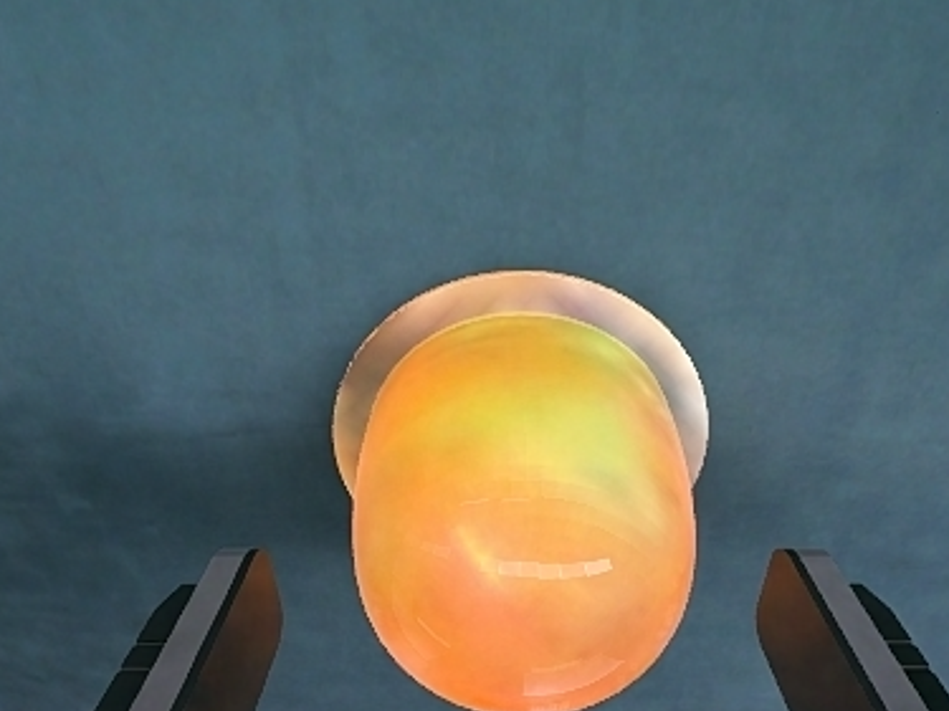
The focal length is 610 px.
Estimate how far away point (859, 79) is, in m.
0.11
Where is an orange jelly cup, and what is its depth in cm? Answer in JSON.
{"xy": [563, 438], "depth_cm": 9.5}
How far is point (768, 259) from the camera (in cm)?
12.2
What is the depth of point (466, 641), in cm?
9.0
